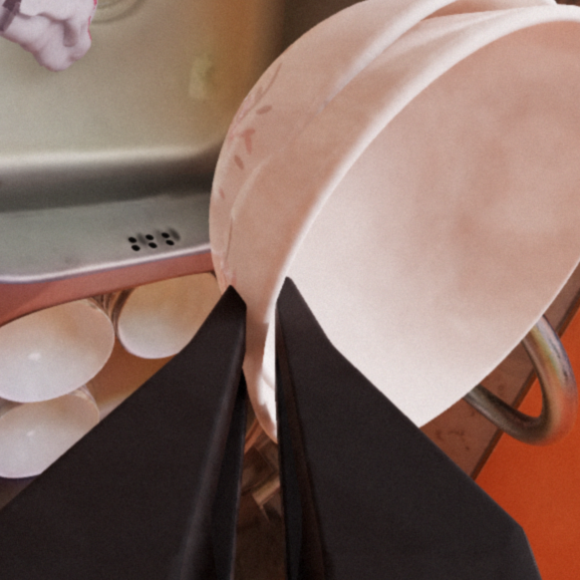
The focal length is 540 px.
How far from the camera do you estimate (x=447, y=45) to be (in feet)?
0.276

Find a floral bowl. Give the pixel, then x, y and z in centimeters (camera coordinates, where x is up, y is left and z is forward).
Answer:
[257,128], at (3.3, 0.7, 10.9)

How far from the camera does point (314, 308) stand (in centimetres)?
16.9

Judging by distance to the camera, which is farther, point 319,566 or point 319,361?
point 319,361

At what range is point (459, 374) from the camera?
171 mm

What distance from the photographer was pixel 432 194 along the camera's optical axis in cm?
17.4

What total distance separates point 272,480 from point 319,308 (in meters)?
0.545

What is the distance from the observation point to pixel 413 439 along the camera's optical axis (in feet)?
0.200

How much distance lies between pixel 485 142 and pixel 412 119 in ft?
0.080

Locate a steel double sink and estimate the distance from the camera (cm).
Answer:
(12, 298), 39.4 cm

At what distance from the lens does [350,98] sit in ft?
0.295

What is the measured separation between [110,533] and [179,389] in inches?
0.96

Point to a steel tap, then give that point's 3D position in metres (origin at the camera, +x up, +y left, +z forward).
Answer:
[558, 380], at (-0.047, -0.141, 0.279)

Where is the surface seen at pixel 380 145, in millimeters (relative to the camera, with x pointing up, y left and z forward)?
(42, -26, 156)

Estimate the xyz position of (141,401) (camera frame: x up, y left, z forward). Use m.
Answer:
(-0.014, 0.019, 0.067)

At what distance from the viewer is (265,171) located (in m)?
0.100

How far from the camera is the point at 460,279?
179mm

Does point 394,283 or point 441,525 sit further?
point 394,283

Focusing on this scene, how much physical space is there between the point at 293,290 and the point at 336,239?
6.6cm

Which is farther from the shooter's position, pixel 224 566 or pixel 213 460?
pixel 224 566
